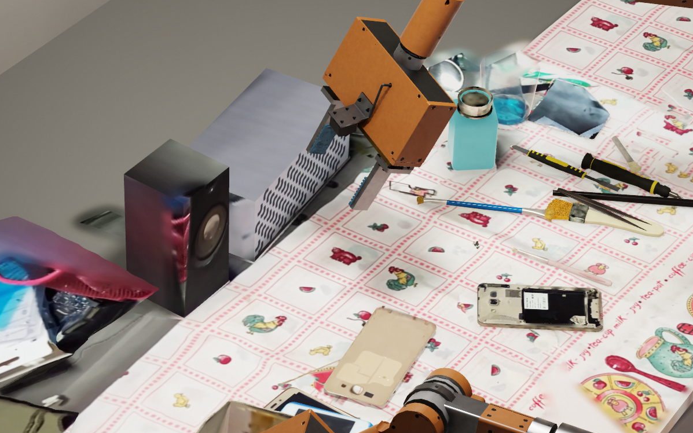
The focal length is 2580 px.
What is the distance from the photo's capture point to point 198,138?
307.5 centimetres

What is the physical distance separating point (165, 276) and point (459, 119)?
1.445 ft

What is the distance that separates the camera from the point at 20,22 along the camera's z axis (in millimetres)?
3570

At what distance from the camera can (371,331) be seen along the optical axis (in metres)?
2.952

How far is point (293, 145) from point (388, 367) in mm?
323

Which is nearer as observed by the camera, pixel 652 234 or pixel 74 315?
pixel 74 315

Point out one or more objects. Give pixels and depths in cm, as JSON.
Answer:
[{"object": "opened smartphone", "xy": [545, 307], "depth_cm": 298.9}, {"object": "blue grey sheet", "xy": [585, 118], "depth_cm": 327.0}, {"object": "clear round container", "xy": [511, 93], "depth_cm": 321.6}, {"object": "teal bottle", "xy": [462, 140], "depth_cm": 315.6}, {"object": "gold phone back cover", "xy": [384, 338], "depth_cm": 294.4}, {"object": "black speaker", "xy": [176, 244], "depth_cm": 290.0}]

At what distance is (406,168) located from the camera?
2.858m

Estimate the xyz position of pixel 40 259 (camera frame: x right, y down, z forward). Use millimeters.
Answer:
(-351, 49, 2963)

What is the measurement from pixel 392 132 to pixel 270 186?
23.2 cm

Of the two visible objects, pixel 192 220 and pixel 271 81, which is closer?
pixel 192 220

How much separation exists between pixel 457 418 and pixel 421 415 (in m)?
0.040

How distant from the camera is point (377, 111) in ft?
9.359

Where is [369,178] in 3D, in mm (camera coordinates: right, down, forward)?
(26, -42, 2874)

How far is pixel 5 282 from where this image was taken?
293.1cm

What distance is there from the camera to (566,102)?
10.816 ft

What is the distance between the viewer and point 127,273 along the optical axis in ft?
9.723
